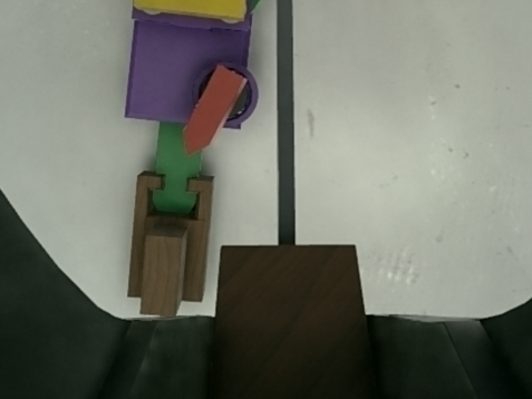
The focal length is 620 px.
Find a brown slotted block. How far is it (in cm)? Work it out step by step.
Position in the image: (174, 246)
Opposite edges: (131, 241), (208, 248)
Span in pixels = √((208 − 131)² + (248 − 241)²) = 77 px
Real span ≈ 4.1 cm
Depth = focal length × real span / span in pixels = 620 × 4.1 / 77 = 33.0 cm
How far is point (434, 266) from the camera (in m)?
0.358
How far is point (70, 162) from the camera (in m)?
0.347
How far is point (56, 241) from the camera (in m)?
0.348
